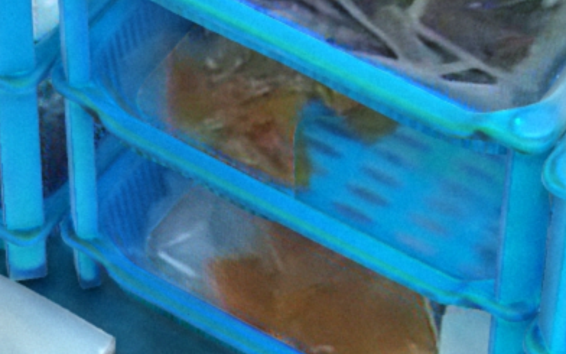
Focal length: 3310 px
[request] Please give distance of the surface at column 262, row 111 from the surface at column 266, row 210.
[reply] 0.09 m
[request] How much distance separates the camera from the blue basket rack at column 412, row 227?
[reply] 1.82 m
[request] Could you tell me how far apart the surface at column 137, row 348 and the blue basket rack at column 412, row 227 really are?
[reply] 0.21 m
